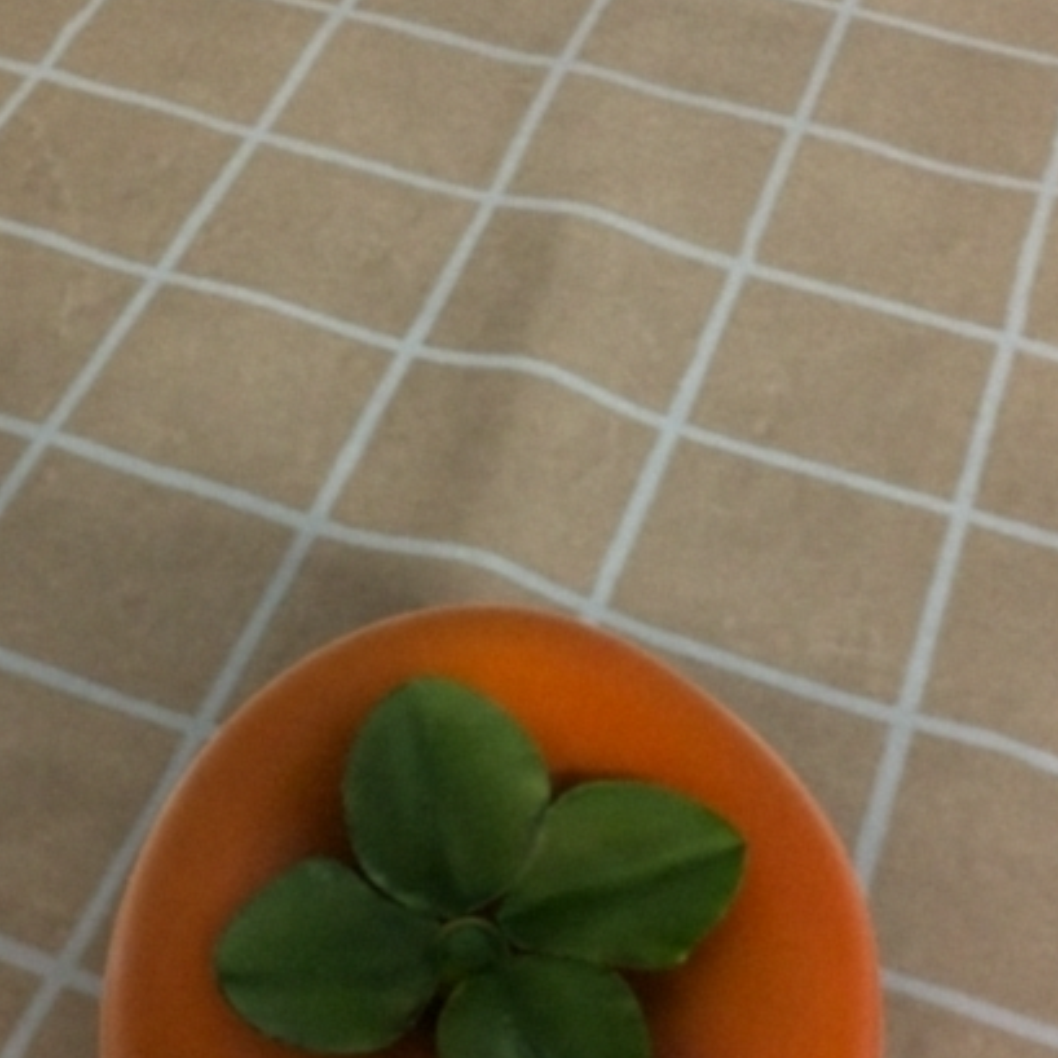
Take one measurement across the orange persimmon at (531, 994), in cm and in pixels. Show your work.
Physical size ≈ 7.6 cm
Endpoints: (104, 994), (881, 994)
Size in pixels = 881 - 104 = 777 px
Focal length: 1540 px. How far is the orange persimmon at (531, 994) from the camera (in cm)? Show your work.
Distance = focal length × physical size / size in pixels = 1540 × 7.6 / 777 = 15.1 cm
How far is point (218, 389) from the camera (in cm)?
25.8
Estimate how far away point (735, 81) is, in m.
0.30
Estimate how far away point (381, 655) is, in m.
0.17
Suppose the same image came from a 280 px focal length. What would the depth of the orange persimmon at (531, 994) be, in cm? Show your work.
Distance = focal length × physical size / size in pixels = 280 × 7.6 / 777 = 2.7 cm
